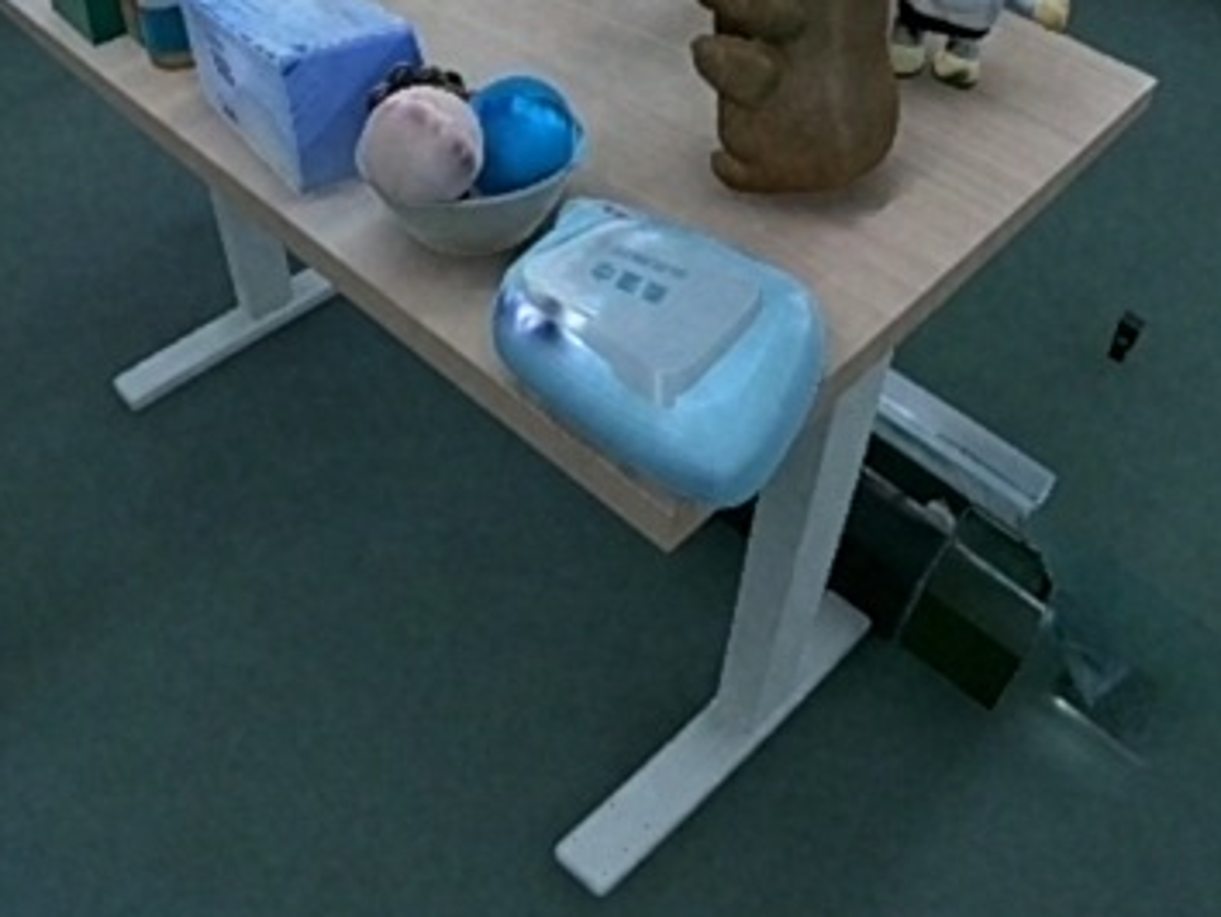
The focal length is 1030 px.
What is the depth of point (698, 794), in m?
1.114
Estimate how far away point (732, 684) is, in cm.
111.7
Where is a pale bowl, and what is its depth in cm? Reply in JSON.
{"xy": [481, 225], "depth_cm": 49.6}
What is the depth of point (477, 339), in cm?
48.6
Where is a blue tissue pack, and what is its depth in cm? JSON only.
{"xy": [250, 29], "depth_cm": 53.5}
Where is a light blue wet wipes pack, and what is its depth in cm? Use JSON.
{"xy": [684, 394], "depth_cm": 40.6}
